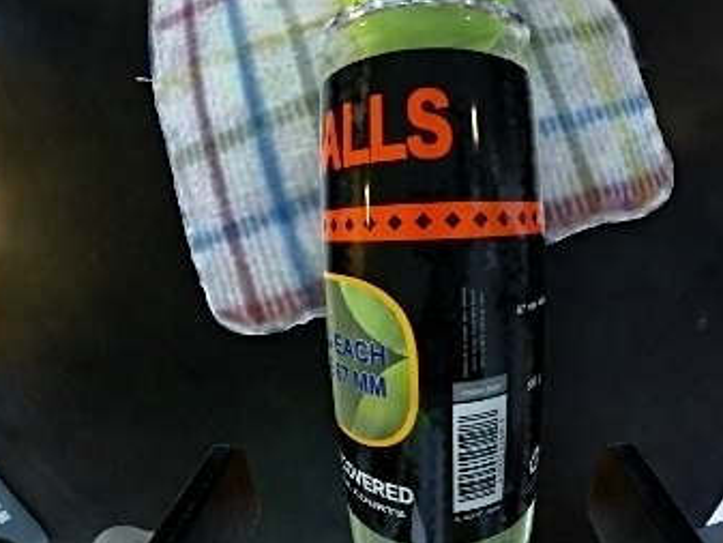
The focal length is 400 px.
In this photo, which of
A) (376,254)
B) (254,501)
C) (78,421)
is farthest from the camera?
(78,421)

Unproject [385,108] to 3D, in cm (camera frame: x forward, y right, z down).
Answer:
(9.7, 0.5, -4.2)

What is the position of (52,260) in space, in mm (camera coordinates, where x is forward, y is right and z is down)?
(212, -207, 1)

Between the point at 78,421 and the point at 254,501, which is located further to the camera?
the point at 78,421

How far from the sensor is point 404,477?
10.7 cm

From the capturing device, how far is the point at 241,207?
7.19 inches

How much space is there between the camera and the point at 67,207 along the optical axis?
0.206 m

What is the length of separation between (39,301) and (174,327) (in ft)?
0.417

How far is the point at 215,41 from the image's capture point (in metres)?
0.178

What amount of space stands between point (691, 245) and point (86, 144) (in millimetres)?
353

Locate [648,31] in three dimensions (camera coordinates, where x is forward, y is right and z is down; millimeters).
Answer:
(146, 154, -128)

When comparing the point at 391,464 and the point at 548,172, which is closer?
the point at 391,464

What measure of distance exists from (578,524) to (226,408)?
0.207 m

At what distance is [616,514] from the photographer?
2.23 inches

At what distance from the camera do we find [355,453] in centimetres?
11.9

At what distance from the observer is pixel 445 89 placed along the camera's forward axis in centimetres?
9.2

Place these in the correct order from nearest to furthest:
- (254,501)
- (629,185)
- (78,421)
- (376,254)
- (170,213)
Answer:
(254,501) → (376,254) → (629,185) → (170,213) → (78,421)

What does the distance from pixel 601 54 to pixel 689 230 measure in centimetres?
10.3

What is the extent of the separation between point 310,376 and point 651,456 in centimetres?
19.3

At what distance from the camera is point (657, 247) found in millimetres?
158

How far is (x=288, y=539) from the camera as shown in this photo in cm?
20.1

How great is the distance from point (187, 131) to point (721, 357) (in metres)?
0.318

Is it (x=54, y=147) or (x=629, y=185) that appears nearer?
(x=629, y=185)
